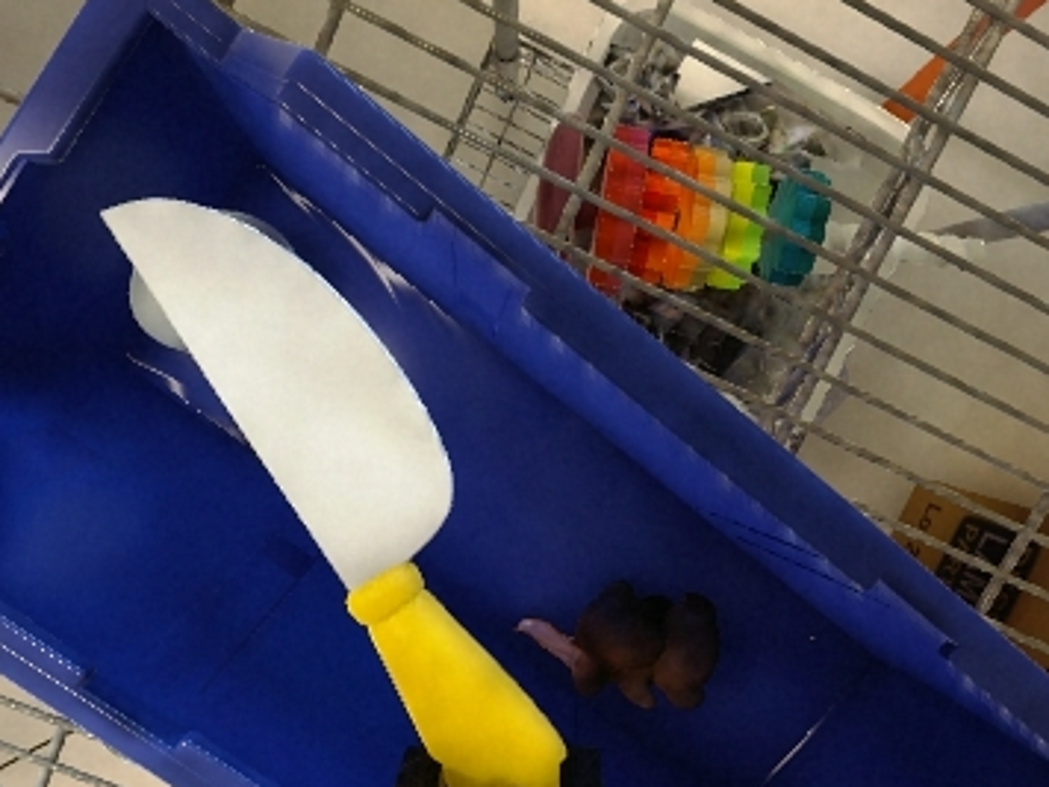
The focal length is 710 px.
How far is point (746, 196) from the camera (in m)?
0.600
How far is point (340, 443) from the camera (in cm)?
11.7
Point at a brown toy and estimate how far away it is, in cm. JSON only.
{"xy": [593, 655], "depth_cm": 26.2}
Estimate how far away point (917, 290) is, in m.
0.978
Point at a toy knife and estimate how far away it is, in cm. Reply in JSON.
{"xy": [228, 284], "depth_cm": 11.4}
